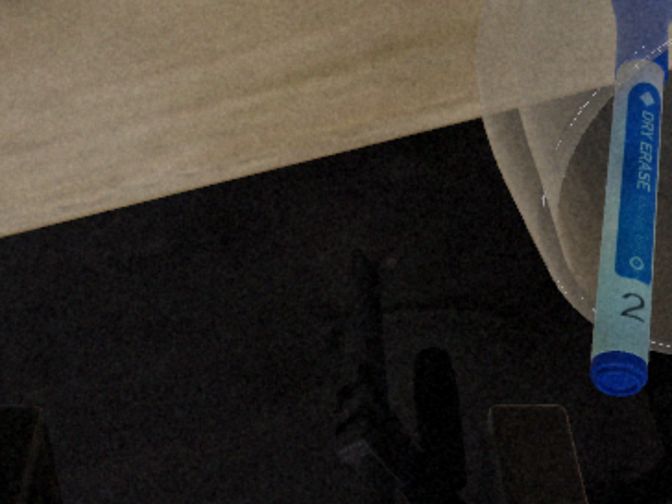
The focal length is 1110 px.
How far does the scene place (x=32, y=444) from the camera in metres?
0.103

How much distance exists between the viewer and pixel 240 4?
311 mm

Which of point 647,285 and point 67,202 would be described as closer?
point 647,285

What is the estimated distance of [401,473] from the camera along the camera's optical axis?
46.2cm

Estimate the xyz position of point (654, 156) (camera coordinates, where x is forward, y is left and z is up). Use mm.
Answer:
(216, -61, 19)

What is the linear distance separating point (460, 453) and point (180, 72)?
0.920 ft

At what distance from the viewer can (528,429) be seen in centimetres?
10.5

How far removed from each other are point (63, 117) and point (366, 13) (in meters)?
0.096

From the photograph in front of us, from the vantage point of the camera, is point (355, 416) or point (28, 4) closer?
point (28, 4)

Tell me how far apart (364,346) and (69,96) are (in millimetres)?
219

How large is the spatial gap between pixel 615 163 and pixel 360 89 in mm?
126

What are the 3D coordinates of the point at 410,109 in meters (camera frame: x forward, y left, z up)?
(0.335, -0.022, 0.043)

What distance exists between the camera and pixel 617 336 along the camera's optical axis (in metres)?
0.191

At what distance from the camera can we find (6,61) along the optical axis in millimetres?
319

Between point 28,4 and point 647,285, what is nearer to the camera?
point 647,285

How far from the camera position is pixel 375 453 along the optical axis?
451 mm

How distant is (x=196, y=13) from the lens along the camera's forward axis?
0.312 meters

